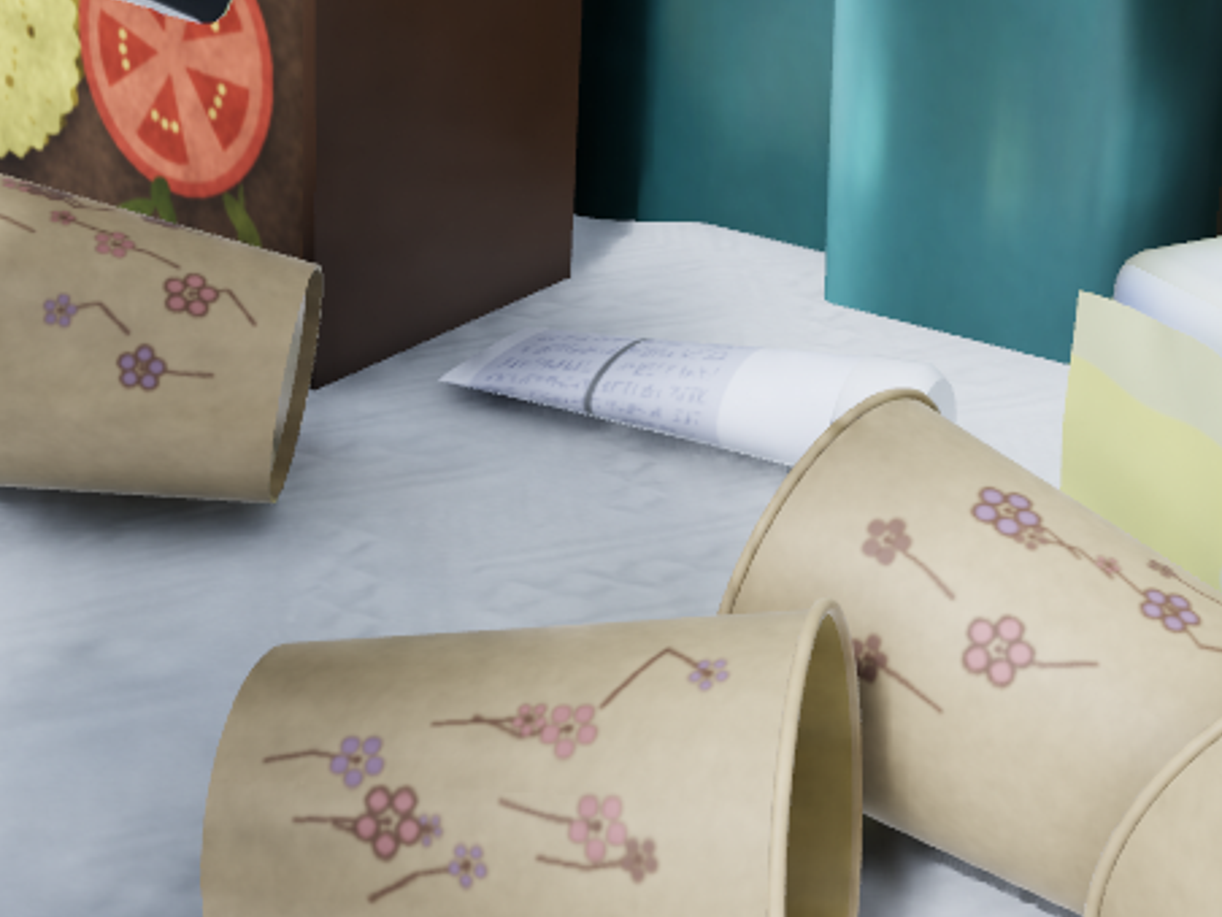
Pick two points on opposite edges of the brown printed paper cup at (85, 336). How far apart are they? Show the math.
Real size ≈ 5.9 cm
Edge pixels: (55, 489), (112, 205)
Size in pixels = sqrt((112 - 55)^2 + (489 - 205)^2) = 290 px
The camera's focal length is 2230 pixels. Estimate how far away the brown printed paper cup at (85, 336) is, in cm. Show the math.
Distance from the camera = focal length * real size / size in pixels = 2230 * 5.9 / 290 = 45.4 cm
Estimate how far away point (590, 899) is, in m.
0.286
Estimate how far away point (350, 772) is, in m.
0.301
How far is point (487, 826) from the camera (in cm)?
29.2
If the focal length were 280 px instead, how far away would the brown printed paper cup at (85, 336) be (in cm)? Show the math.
Distance from the camera = focal length * real size / size in pixels = 280 * 5.9 / 290 = 5.7 cm
